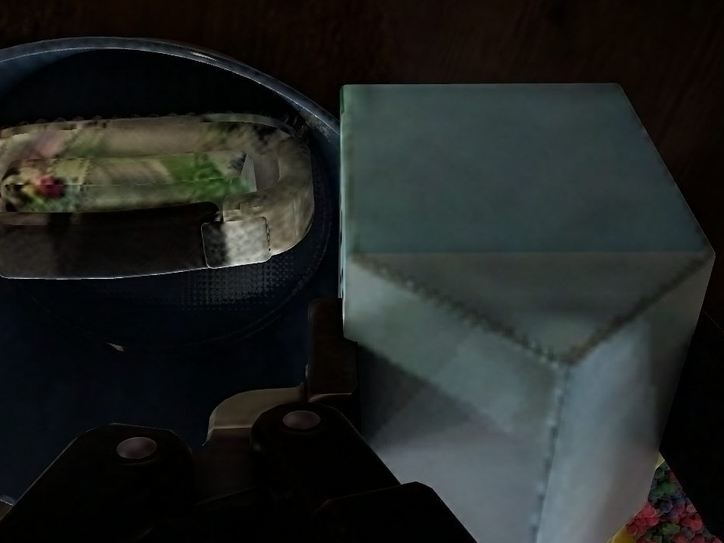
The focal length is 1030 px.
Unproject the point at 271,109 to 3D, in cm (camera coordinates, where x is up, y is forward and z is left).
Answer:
(5.2, 33.3, 2.9)

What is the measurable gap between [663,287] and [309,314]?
0.172 feet

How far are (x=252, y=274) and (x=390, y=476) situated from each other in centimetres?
26.4

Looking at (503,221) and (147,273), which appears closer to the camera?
(503,221)

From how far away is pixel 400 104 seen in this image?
6.92 inches

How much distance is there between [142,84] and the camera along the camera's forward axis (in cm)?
32.5

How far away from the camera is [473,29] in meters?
0.323

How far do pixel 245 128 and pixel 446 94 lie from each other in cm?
13.9

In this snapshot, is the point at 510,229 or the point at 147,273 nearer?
the point at 510,229

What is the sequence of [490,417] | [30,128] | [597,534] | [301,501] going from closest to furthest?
[301,501] < [490,417] < [597,534] < [30,128]

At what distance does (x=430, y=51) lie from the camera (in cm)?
32.7

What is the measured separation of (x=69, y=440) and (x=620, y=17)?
231 millimetres

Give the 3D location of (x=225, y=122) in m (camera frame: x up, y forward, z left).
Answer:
(0.044, 0.306, 0.041)

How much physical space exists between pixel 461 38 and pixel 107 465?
0.242 m

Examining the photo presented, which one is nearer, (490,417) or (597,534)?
(490,417)

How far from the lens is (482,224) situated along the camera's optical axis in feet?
0.475

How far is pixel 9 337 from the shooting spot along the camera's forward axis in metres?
0.359

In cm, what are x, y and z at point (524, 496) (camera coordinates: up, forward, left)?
(-2.9, 13.6, -2.1)

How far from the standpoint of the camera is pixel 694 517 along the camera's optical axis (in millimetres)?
412

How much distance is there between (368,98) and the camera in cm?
17.7

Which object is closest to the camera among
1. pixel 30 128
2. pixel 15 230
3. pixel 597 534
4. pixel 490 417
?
pixel 490 417

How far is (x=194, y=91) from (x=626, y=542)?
239mm

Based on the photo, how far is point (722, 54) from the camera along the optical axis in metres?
0.333
